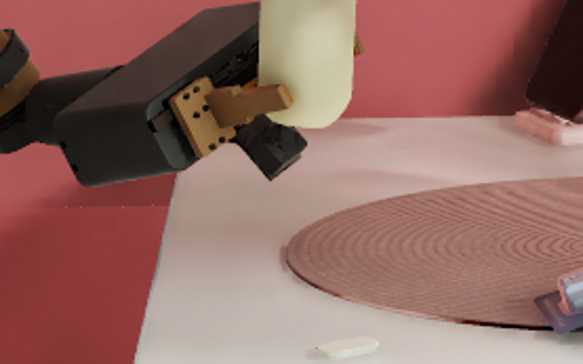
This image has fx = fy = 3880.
depth at the spot at column 384, row 28: 2.6 m
the black phone at column 571, row 78 distance from lens: 2.5 m
the spot at column 243, row 129 distance to camera: 2.2 m
more distant of the spot at column 375, row 28 / the spot at column 228, row 70: the spot at column 375, row 28
depth to the spot at column 373, row 87: 2.6 m
